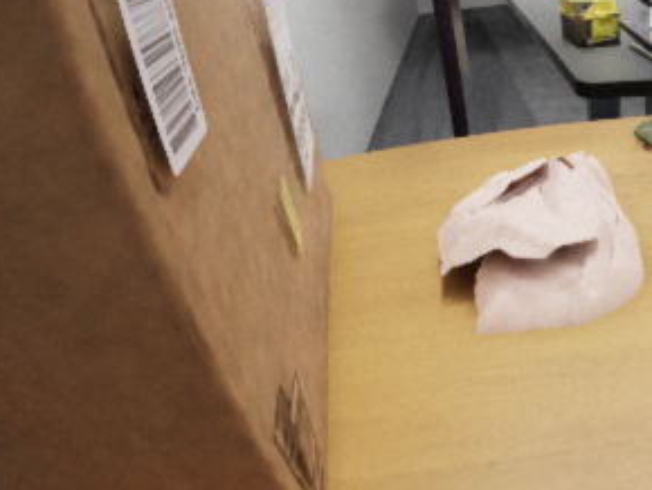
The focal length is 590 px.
is the cardboard box at (x=16, y=129) behind the pale pink cloth at (x=527, y=219) depth-wise
=> No
Find the depth of the point at (x=66, y=32).
=> The depth is 5.7 inches.
Check: the point at (x=518, y=304) nearer than 6.1 inches to camera?
=> No
Find the distance between the point at (x=241, y=358) and the camera.
=> About 9.2 inches from the camera.
How far does the point at (x=115, y=351) lie from the point of view of this shot?
=> The depth is 7.9 inches.
How far is it from the cardboard box at (x=16, y=129) over to the pale pink cloth at (x=527, y=219)?
=> Looks like 13.1 inches.
Compute the depth of the point at (x=279, y=475) in camera coordinates.
=> I'd estimate 9.6 inches.
Any idea how far the point at (x=313, y=479) is from the point at (x=241, y=358)?
=> Roughly 3.6 inches.
